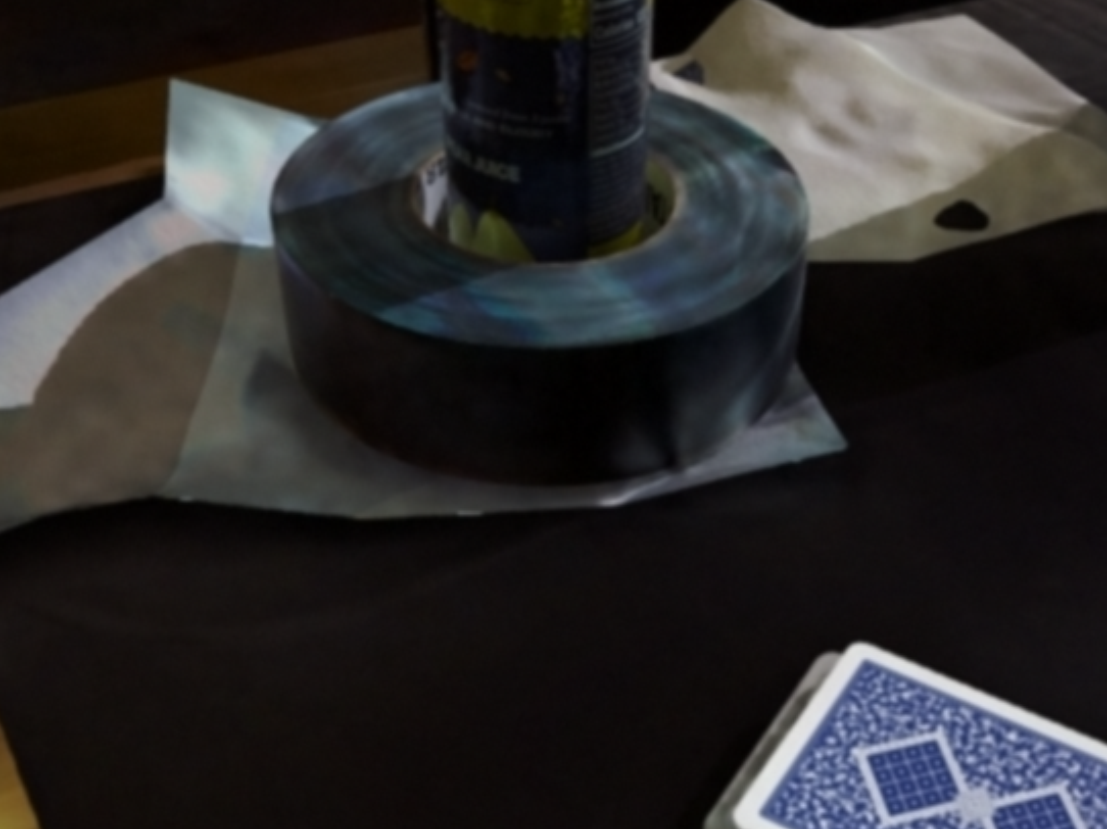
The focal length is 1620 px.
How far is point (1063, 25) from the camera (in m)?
0.706
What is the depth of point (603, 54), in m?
0.418
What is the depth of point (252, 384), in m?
0.468
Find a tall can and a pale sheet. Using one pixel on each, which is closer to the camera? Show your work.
Tall can: pixel (527, 7), depth ≈ 40.4 cm
Pale sheet: pixel (64, 358), depth ≈ 45.0 cm
Depths: 40.4 < 45.0
Closer to the camera: tall can
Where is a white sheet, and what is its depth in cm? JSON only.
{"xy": [846, 127], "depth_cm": 60.8}
